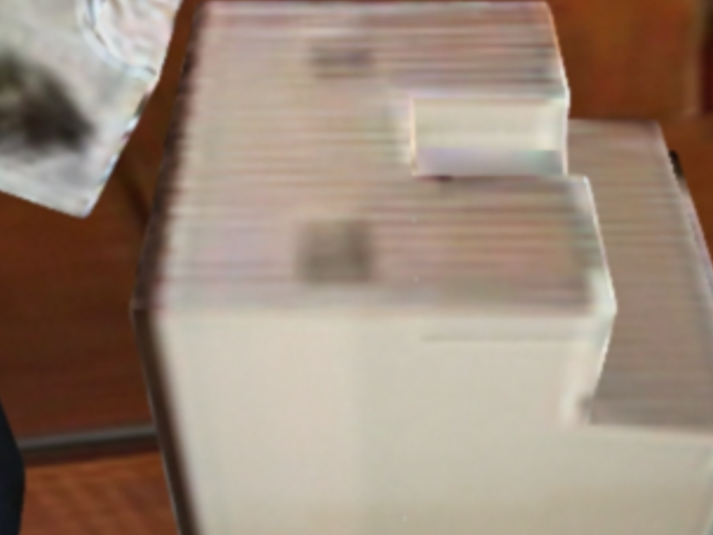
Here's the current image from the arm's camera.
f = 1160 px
| camera depth of point (608, 254) | 3.9 in. |
| point (486, 8) L-R distance from jaws | 0.2 in right. |
| fingertip distance (point (519, 144)) | 1.2 in. |
| point (608, 254) lateral side relative to the gripper | Right. |
| fingers to point (486, 8) forward along the gripper's pointing direction | 0.8 in. |
